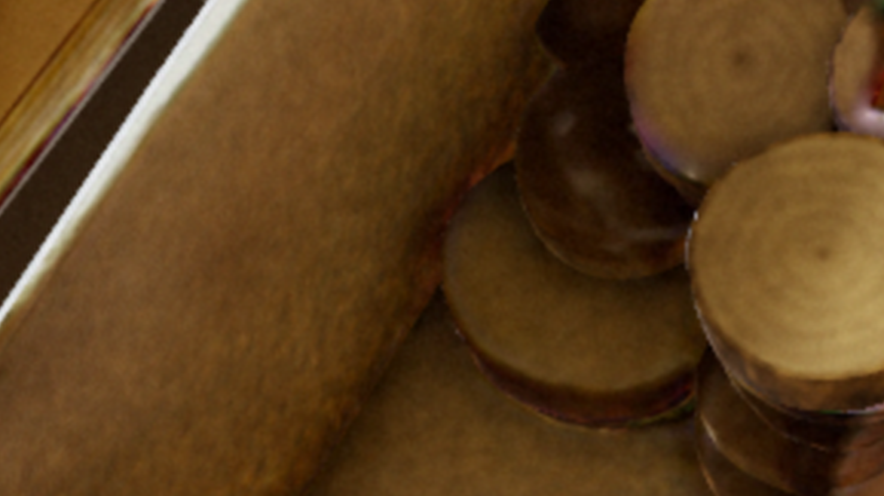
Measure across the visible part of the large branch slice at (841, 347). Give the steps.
Real size ~ 7.8 cm
Edges: (789, 138), (874, 477)
Size in the image = sqrt((874 - 789)**2 + (477 - 138)**2) = 349 px
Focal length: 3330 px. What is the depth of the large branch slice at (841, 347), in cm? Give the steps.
Depth = focal length * real size / size in the image = 3330 * 7.8 / 349 = 74.4 cm
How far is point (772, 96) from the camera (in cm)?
76.5
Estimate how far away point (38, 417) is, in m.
0.69
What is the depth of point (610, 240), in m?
0.78
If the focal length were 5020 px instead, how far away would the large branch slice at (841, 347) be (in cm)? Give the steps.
Depth = focal length * real size / size in the image = 5020 * 7.8 / 349 = 112.2 cm
